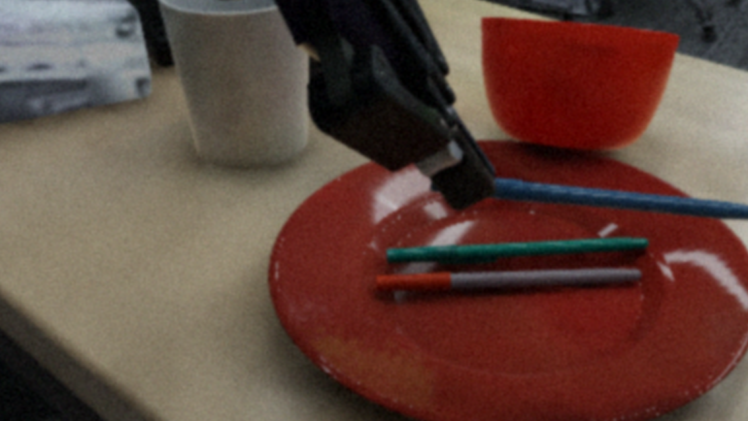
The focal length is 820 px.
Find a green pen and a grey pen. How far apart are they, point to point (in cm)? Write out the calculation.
Green pen: at (576, 247), depth ≈ 47.5 cm
Grey pen: at (502, 282), depth ≈ 45.2 cm
Gap in the image plane ≈ 4.7 cm
Depth gap = 47.5 − 45.2 = 2.3 cm
Total distance = √(gap in the image plane² + depth gap²) = √(4.7² + 2.3²) = 5.2 cm
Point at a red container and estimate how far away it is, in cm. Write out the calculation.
Location: (589, 80)
Opposite edges: (484, 76), (664, 94)
Apparent size = √((664 − 484)² + (94 − 76)²) = 181 px
Physical size ≈ 12.2 cm
Depth = focal length × physical size / apparent size = 820 × 12.2 / 181 = 55.3 cm
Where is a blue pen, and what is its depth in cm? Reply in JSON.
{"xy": [657, 200], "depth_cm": 35.7}
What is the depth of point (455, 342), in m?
0.42
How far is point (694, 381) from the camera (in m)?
0.37
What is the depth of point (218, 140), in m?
0.56
